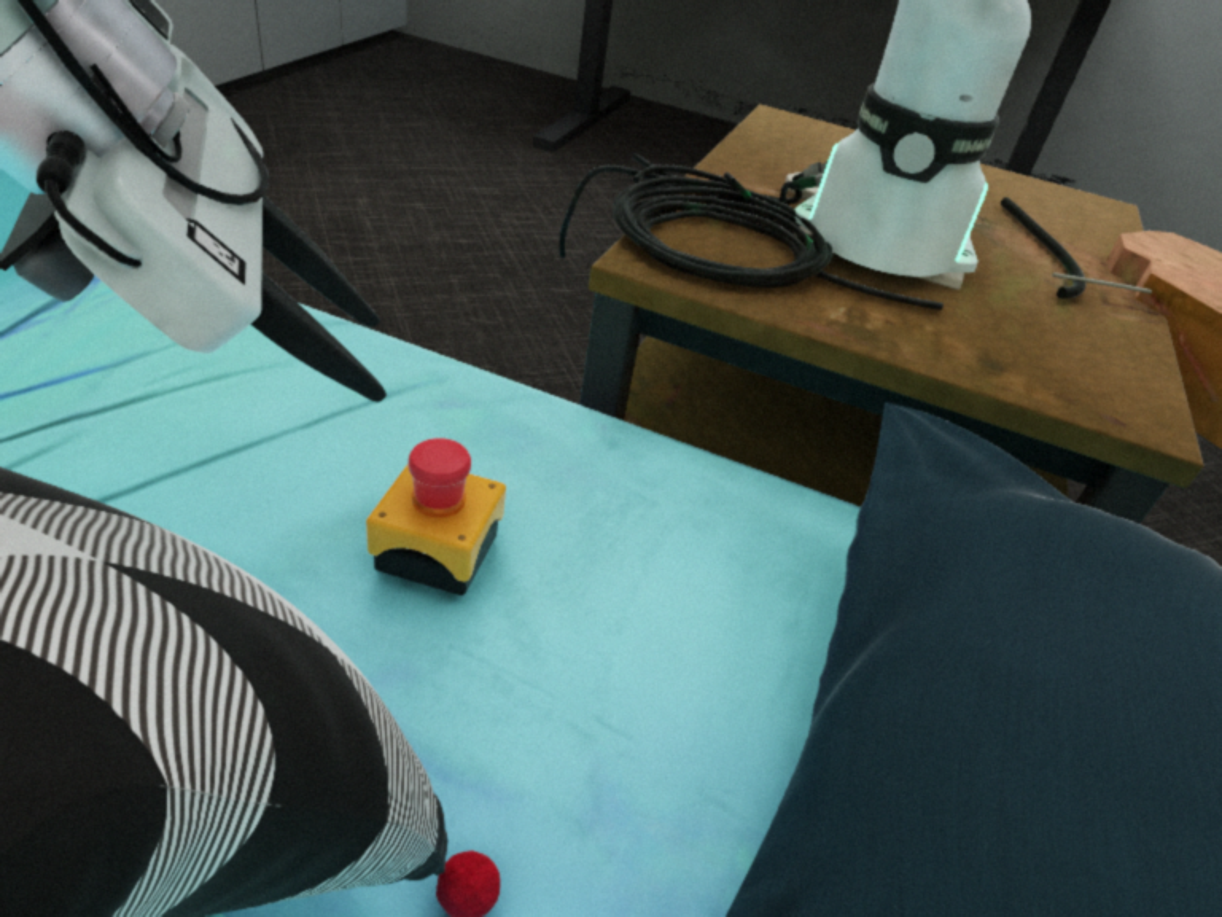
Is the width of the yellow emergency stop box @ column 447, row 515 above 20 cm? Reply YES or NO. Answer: NO
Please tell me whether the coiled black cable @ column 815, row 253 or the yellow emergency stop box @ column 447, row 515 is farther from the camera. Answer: coiled black cable
